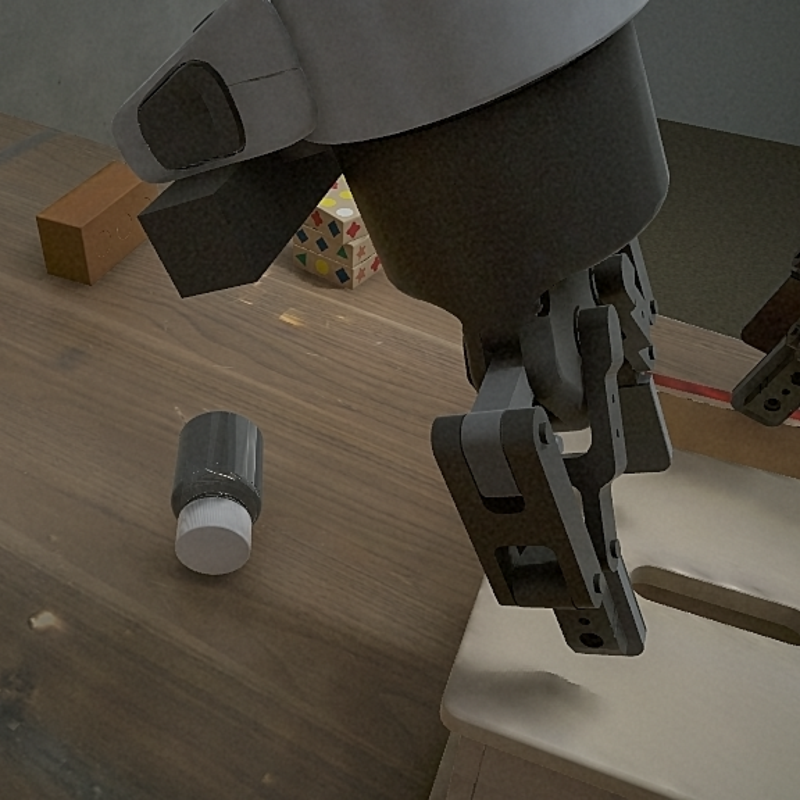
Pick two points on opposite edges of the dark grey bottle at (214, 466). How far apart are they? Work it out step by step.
Real size ≈ 4.5 cm
Edges: (176, 463), (262, 470)
Size in pixels = √((262 - 176)² + (470 - 463)²) = 86 px
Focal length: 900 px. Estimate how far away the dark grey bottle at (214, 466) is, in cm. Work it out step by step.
Distance = focal length × real size / size in pixels = 900 × 4.5 / 86 = 47.1 cm
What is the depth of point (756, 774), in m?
0.26
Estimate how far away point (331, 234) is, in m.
0.64
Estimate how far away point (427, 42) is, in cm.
17.6
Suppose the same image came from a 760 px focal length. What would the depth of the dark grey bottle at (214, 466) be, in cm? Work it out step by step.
Distance = focal length × real size / size in pixels = 760 × 4.5 / 86 = 39.8 cm
